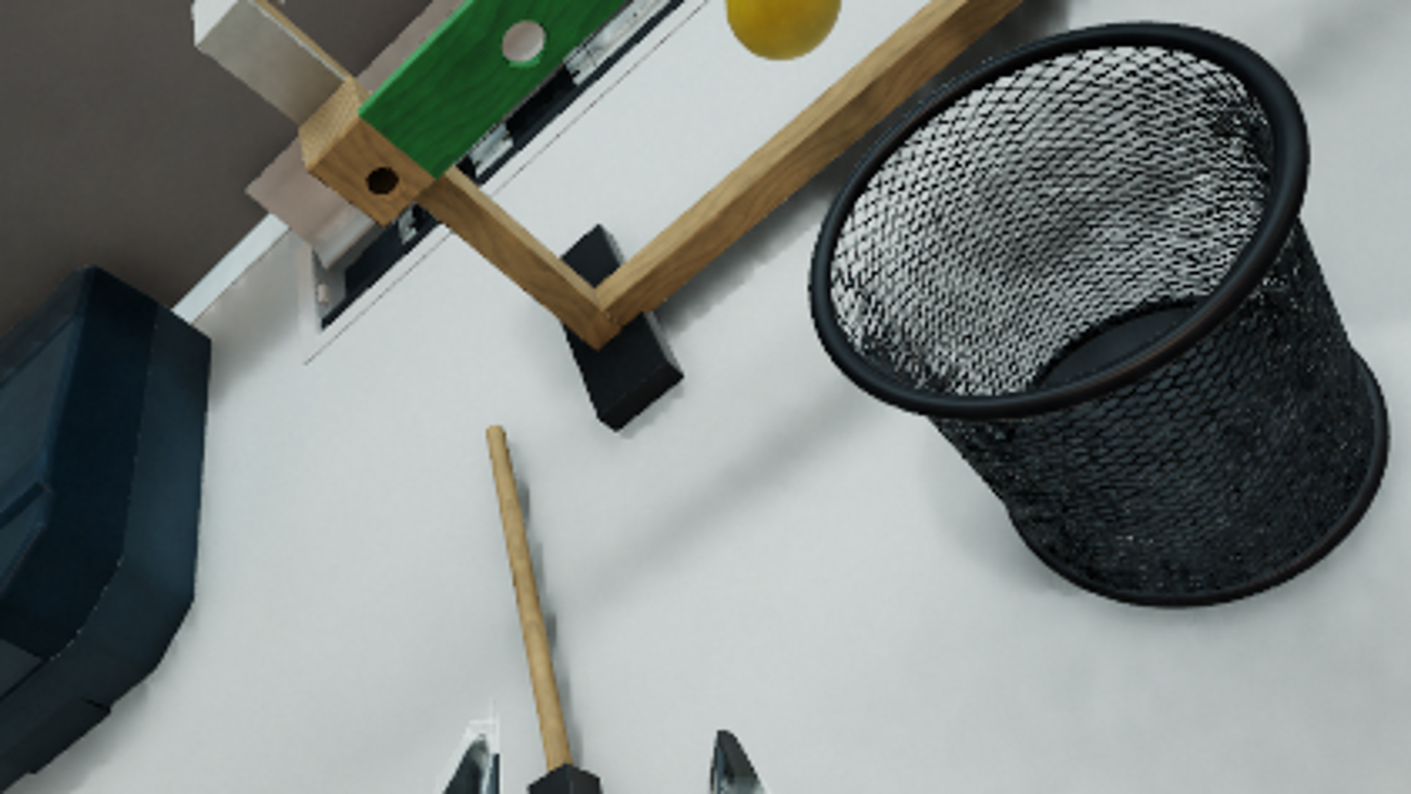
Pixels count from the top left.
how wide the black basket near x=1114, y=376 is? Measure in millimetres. about 83 mm
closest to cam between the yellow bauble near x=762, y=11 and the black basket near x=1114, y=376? the black basket
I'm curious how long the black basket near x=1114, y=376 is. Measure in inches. about 5.1 in
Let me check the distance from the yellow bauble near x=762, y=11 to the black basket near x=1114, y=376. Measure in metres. about 0.171 m
